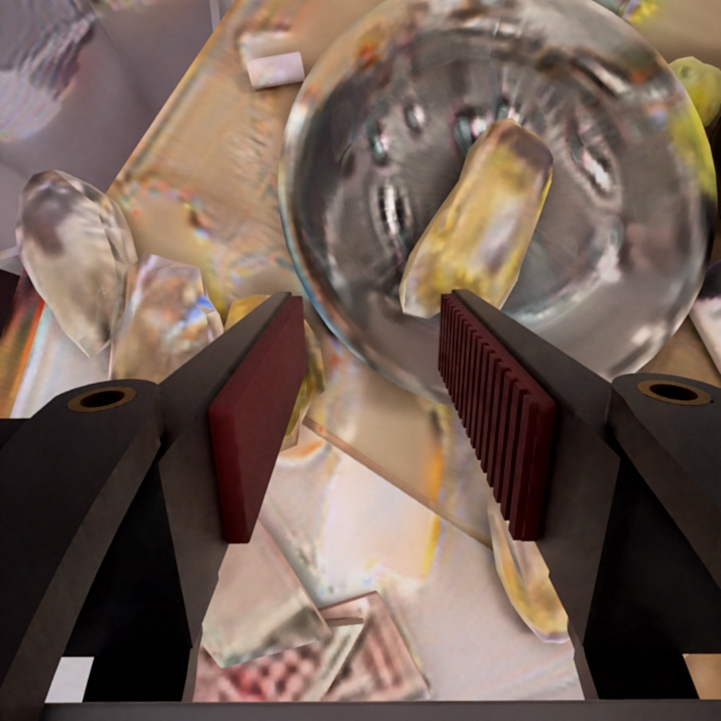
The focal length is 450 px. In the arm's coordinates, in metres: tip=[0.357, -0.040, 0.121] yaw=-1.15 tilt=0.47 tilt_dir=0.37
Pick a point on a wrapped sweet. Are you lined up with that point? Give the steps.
Wrapped sweet: at (491, 216)
Going straight down, the gripper lands at: (369, 346)
Gap right in the picture ≈ 0.042 m
Gap up in the picture ≈ 0.045 m
Picture right, in the arm's axes = (cos(yaw), sin(yaw)) = (cos(-1.15), sin(-1.15)) = (0.408, -0.913)
Picture up, in the arm's axes = (-sin(yaw), cos(yaw)) = (0.913, 0.408)
Move = gap right * picture right + gap up * picture up = 0.042 * (0.408, -0.913) + 0.045 * (0.913, 0.408) = (0.058, -0.020) m
Target = tip + move = (0.357, -0.040) + (0.058, -0.020) = (0.415, -0.060) m
Length of the move = sqrt(0.058^2 + (-0.020)^2) = 0.061 m
Lined up (within 0.02 m)? 0.061 >= 0.02, so no
